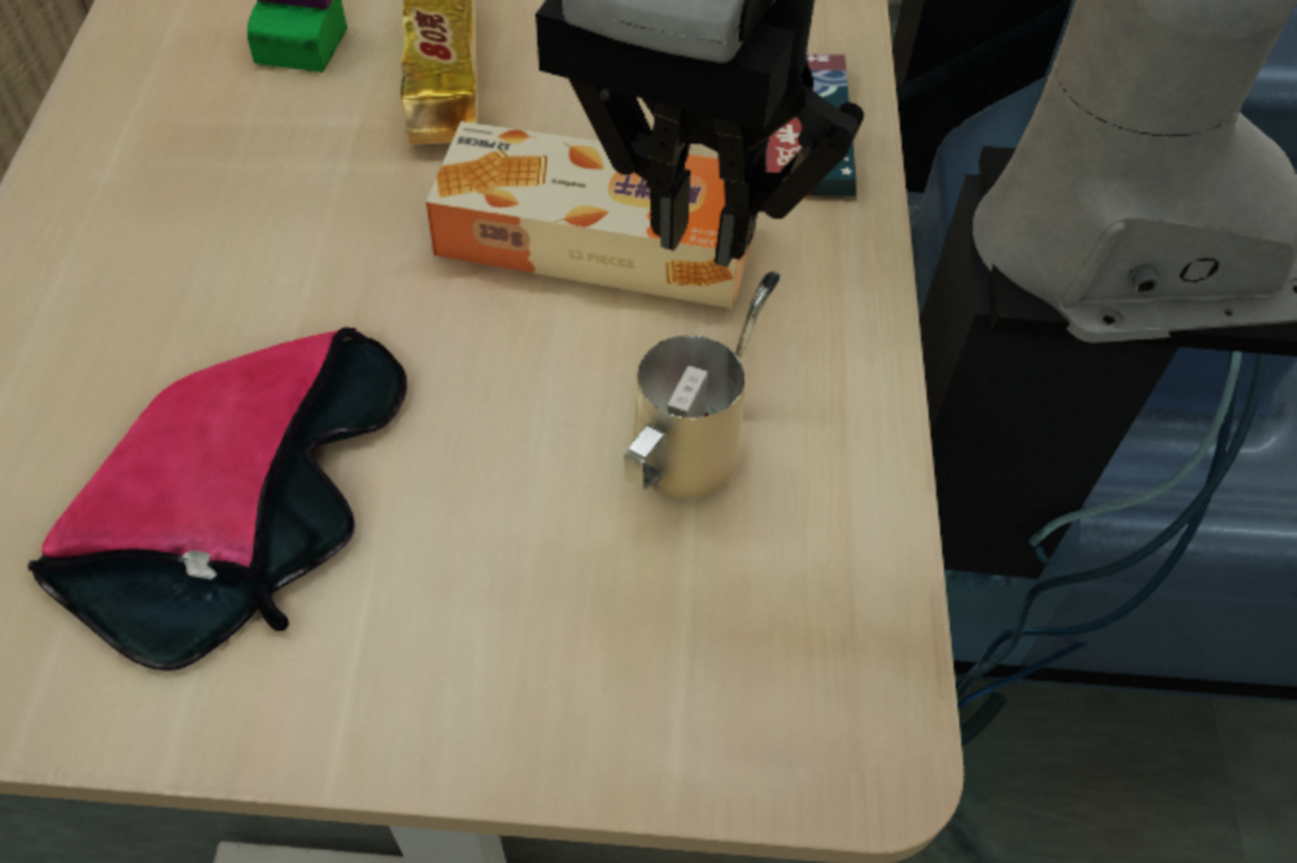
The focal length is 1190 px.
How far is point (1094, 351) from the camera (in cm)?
83.4
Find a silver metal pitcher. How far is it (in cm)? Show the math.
Position in the image: (674, 449)
Opposite edges: (638, 364), (744, 388)
Size in the image = √((744 − 638)² + (388 − 364)²) = 109 px
True size ≈ 6.6 cm
Depth = focal length × true size / size in the image = 1190 × 6.6 / 109 = 72.1 cm
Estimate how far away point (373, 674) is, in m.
0.681
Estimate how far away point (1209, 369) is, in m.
1.124
